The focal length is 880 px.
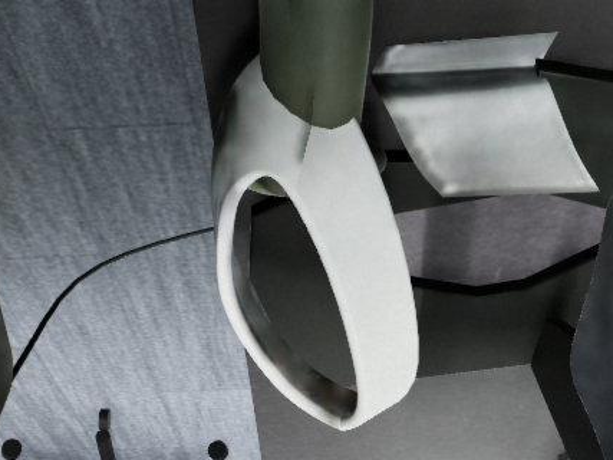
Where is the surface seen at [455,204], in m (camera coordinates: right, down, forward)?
(0.044, -0.007, 0.262)

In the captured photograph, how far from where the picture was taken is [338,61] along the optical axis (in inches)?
7.19

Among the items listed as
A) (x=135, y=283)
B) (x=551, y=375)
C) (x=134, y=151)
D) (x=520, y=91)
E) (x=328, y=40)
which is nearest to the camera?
(x=328, y=40)

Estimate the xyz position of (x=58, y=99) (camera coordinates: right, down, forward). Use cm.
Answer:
(-40.0, -20.9, 140.7)

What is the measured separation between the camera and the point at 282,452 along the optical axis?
414 mm

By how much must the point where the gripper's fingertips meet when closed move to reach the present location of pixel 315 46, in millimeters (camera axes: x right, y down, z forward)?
(3, -40, 101)

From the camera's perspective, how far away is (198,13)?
0.202 metres

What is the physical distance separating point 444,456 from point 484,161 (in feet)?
0.769

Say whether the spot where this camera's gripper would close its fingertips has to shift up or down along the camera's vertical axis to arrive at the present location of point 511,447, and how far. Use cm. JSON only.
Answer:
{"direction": "down", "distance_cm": 10.0}

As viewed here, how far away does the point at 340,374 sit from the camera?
0.339 meters

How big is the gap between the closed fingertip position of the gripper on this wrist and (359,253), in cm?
13.4

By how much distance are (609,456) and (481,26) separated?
0.495ft

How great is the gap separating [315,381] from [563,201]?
0.090 m

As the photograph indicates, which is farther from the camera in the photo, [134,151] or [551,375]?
[134,151]

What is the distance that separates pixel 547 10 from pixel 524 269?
0.109m

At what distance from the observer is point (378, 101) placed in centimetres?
22.6

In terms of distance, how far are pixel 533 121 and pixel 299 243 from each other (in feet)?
0.272

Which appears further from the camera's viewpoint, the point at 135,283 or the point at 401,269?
the point at 135,283

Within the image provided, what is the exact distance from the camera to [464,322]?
0.308 metres

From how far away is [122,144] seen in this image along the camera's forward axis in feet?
4.909

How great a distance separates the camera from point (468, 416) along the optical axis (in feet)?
1.259

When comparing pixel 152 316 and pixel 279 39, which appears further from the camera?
pixel 152 316

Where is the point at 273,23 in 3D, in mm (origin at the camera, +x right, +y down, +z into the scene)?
(-7, -43, 181)

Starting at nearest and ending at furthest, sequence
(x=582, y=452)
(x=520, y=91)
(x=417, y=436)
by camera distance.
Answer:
(x=520, y=91) < (x=582, y=452) < (x=417, y=436)

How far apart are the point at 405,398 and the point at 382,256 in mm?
168

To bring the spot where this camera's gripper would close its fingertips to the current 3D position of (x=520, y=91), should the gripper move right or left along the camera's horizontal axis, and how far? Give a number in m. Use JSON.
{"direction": "right", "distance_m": 0.053}

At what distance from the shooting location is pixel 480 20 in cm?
20.5
